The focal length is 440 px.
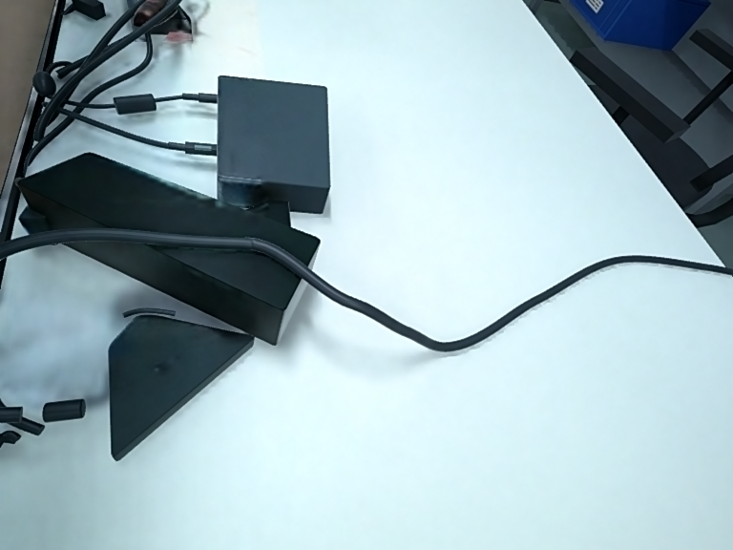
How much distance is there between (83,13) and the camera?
0.483 meters

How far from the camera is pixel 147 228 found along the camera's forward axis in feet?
0.977

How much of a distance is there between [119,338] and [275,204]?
166 mm

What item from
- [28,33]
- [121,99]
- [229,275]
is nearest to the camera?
[229,275]

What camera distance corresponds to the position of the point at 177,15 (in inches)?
19.71

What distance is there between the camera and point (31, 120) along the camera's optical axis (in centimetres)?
39.2

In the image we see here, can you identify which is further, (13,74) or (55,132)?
(13,74)

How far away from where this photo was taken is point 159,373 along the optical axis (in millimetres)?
291

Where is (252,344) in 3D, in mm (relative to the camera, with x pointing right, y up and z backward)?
(-84, -51, -328)

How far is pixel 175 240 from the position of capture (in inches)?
11.42

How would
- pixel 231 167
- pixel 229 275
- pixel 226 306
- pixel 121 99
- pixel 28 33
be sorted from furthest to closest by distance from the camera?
pixel 28 33
pixel 121 99
pixel 231 167
pixel 226 306
pixel 229 275

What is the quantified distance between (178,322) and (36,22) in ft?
1.264

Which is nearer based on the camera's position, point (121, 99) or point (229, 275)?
point (229, 275)

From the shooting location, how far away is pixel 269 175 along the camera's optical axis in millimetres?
382

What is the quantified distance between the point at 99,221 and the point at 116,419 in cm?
12.8

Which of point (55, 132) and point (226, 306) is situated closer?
point (226, 306)

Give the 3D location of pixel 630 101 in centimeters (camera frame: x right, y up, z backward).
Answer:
(51.5, 33.8, -86.5)

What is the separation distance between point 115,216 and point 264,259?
0.102 m

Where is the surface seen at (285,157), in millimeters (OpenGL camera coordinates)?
(-73, 106, -399)

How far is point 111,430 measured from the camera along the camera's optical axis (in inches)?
10.46

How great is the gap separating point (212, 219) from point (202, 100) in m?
0.184

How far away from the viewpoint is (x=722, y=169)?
34.20 inches

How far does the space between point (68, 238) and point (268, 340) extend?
0.144 m
